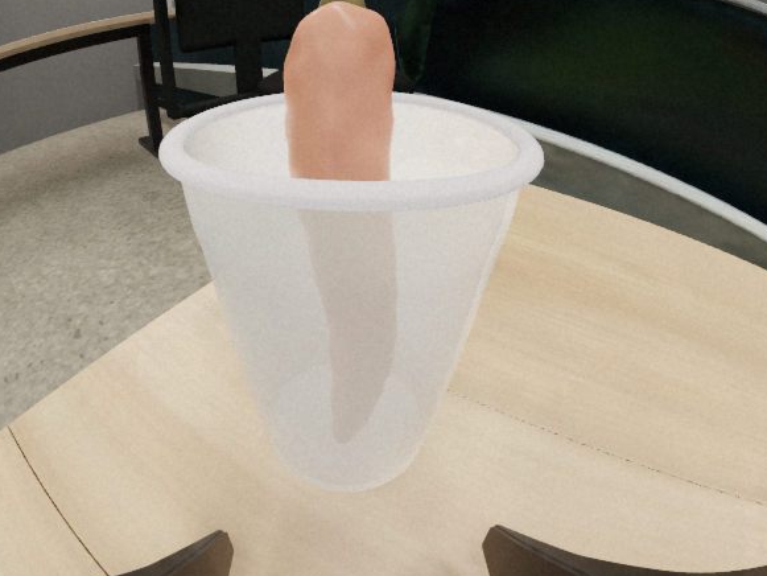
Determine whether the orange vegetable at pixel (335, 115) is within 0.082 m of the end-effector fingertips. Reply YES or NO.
NO.
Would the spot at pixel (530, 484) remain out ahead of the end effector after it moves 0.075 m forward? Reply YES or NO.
NO.
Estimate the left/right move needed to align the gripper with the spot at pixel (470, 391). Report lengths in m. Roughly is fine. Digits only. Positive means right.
+0.05
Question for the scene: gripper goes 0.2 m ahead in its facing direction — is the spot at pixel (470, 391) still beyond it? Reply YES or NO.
NO.
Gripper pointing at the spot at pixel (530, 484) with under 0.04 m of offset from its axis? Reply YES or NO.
NO.
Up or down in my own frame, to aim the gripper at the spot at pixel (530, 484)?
down
